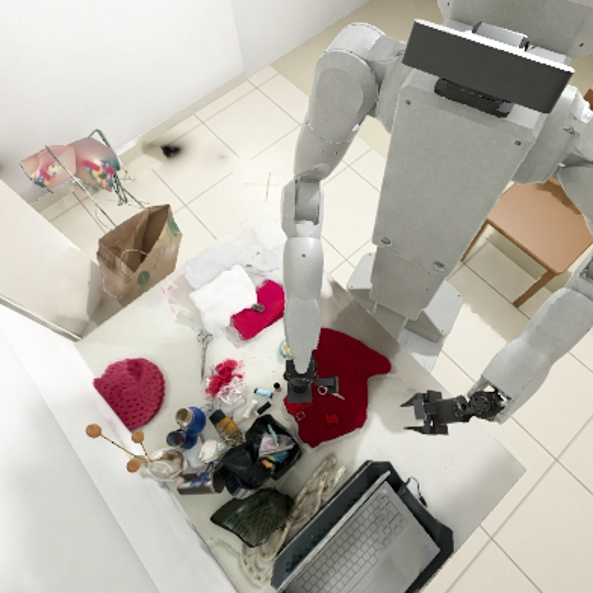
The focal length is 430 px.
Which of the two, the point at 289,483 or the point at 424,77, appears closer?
the point at 424,77

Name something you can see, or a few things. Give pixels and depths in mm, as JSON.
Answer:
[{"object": "brown paper carrier bag", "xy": [155, 229], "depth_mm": 1641}, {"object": "grey open laptop", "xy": [359, 557], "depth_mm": 1096}, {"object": "bud vase", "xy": [173, 459], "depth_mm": 1212}, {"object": "light grey garment", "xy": [214, 267], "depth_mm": 1457}, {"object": "white cloth", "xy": [220, 304], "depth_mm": 1400}, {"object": "black pouch", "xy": [235, 462], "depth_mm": 1177}]

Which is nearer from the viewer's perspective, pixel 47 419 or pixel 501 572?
pixel 47 419

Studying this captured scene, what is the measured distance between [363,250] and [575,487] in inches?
57.13

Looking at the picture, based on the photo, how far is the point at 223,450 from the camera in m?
1.219

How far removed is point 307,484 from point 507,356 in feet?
2.156

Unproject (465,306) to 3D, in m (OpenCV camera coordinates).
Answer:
(0.873, 0.050, 2.174)

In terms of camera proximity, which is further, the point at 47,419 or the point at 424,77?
the point at 47,419

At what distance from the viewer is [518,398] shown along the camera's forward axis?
908mm

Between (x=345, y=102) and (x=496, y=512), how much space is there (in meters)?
1.842

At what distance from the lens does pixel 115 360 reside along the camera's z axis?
141.2 cm

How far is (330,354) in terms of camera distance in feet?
4.422

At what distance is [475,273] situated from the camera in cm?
223.7

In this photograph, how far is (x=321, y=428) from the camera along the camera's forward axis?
1.272m

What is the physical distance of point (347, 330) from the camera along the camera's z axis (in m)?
1.394

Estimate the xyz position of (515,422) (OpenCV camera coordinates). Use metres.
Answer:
(1.008, 0.579, 1.954)

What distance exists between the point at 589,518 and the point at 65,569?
2.015 metres

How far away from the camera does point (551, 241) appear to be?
70.29 inches
